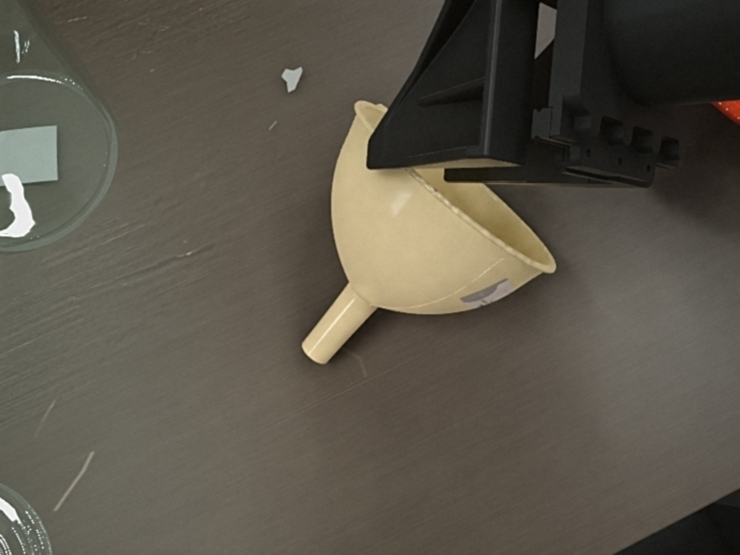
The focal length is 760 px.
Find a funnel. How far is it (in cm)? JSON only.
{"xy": [468, 263], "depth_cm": 30.9}
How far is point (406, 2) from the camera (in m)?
0.435
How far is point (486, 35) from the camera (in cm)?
25.2
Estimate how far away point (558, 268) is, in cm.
39.9
